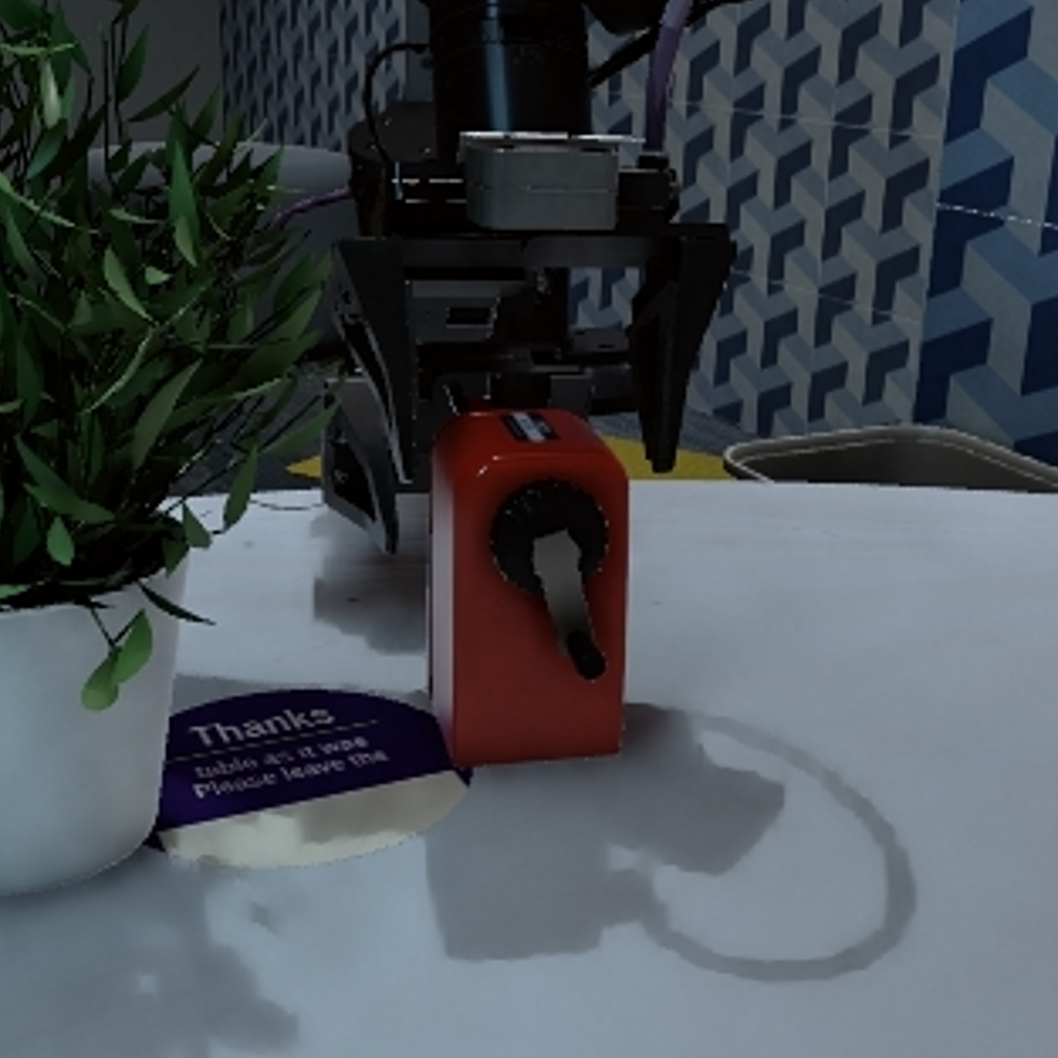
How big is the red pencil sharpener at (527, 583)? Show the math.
Real span ≈ 12.7 cm
Opposite edges: (527, 409), (527, 763)
Apparent span = 763 - 409 = 354 px
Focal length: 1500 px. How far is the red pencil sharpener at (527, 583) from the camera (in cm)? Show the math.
Distance = focal length × real span / apparent span = 1500 × 12.7 / 354 = 53.8 cm
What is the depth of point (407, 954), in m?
0.426
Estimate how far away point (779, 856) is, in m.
0.483
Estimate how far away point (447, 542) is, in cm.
51.6
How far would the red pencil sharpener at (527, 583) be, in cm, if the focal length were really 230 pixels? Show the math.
Distance = focal length × real span / apparent span = 230 × 12.7 / 354 = 8.3 cm
